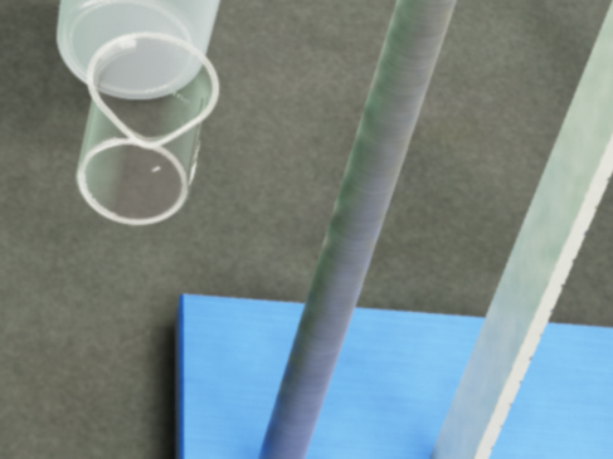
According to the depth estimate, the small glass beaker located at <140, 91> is 72.5 centimetres from the camera.
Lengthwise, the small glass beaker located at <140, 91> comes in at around 5.8 centimetres.
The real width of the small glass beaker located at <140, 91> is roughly 3.4 centimetres.
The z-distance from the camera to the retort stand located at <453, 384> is 68.8 centimetres.
